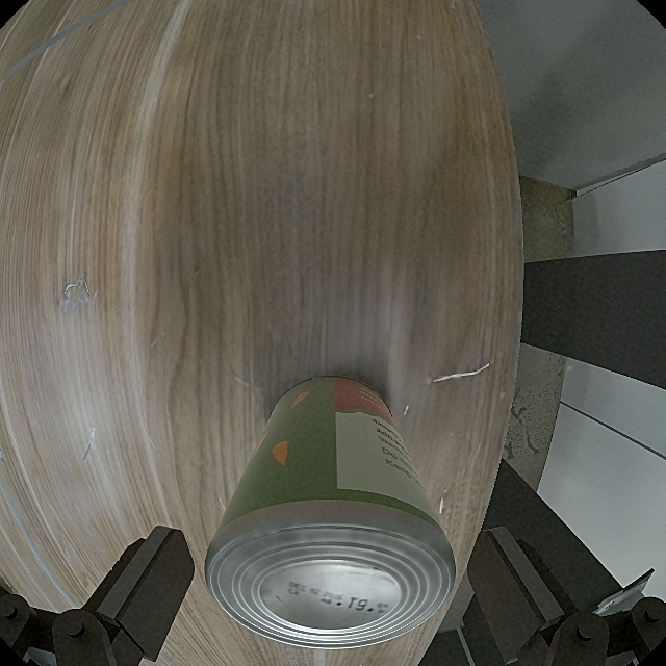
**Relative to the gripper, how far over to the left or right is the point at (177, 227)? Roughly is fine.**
left: 0.08 m

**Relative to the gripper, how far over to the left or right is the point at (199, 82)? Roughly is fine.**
left: 0.08 m

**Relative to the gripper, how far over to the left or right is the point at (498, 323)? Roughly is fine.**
right: 0.09 m

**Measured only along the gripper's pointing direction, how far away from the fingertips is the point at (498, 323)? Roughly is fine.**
0.08 m

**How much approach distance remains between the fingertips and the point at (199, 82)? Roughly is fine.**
0.08 m

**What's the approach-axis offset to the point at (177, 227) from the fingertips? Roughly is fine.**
0.08 m

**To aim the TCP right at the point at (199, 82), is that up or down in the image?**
up

